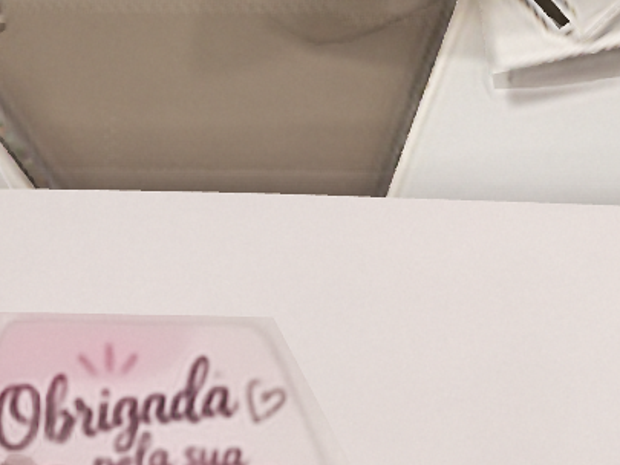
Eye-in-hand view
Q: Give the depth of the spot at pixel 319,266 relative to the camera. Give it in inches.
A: Its depth is about 4.7 inches.
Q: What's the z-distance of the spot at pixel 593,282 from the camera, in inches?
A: Somewhere near 4.7 inches.
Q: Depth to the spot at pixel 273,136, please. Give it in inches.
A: It's roughly 4.9 inches from the lens.
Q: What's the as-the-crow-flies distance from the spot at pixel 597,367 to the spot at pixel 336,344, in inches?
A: I'd say 1.1 inches.
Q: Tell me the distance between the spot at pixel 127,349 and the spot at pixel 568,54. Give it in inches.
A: Best guess: 2.3 inches.
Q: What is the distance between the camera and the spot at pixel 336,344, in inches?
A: Roughly 4.8 inches.
